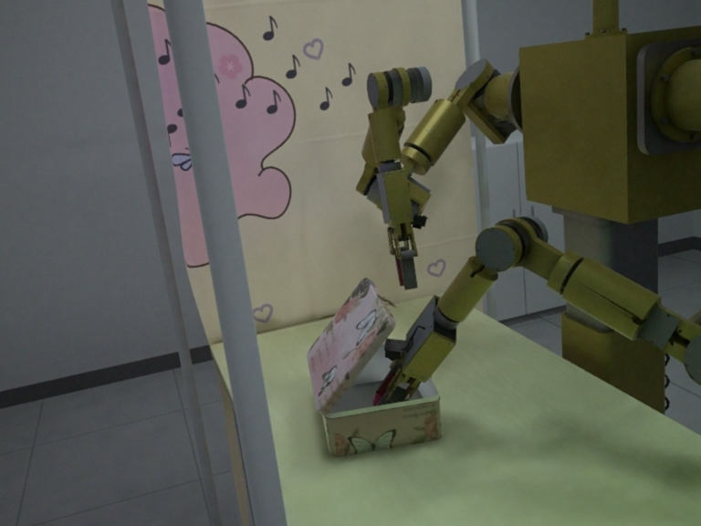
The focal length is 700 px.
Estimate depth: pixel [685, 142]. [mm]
About 1063 mm.
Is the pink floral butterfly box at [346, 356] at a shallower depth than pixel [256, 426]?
No.
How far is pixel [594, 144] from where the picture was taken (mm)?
About 1162 mm.
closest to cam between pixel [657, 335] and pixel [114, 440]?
Pixel [657, 335].
